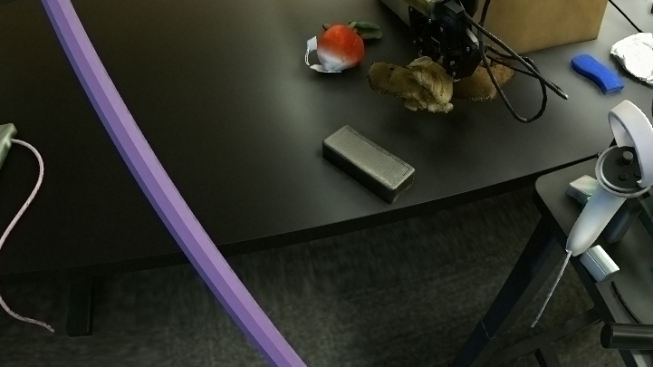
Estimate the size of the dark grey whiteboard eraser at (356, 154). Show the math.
Physical size ≈ 12.9 cm
Endpoints: (329, 135), (406, 190)
Apparent size = √((406 − 329)² + (190 − 135)²) = 95 px
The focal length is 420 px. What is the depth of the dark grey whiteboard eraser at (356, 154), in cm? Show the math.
Distance from the camera = focal length × physical size / apparent size = 420 × 12.9 / 95 = 57.0 cm
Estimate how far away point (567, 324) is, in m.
0.908
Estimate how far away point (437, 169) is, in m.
0.557
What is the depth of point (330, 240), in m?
1.328
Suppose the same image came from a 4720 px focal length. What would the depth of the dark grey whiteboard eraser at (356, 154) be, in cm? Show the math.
Distance from the camera = focal length × physical size / apparent size = 4720 × 12.9 / 95 = 640.9 cm
